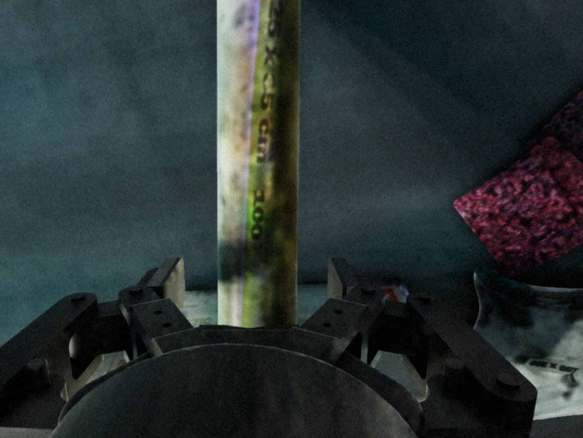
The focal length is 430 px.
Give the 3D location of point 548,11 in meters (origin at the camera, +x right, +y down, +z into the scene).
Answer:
(0.134, -0.108, 0.233)

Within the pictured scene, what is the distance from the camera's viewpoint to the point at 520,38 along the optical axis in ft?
0.786

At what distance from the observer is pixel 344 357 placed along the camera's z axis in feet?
0.375

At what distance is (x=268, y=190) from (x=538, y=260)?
23.0cm

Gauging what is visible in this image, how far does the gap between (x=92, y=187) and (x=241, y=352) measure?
24.5 centimetres

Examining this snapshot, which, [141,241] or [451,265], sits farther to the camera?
[451,265]

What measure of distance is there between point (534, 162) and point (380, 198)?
0.093 meters

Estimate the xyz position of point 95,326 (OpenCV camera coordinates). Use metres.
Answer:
(-0.067, 0.036, 0.142)

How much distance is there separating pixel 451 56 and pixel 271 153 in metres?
0.128

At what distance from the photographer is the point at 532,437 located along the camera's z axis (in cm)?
43.5

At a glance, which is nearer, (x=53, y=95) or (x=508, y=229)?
(x=53, y=95)

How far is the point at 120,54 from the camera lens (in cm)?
23.4

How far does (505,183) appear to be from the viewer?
279mm

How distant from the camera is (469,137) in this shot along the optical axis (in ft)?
0.879

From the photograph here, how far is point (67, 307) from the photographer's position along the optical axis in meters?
0.137

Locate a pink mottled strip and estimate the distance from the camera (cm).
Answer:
(563, 168), 27.5 cm

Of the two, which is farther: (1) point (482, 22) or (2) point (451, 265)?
(2) point (451, 265)

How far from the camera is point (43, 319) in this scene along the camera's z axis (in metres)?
0.129
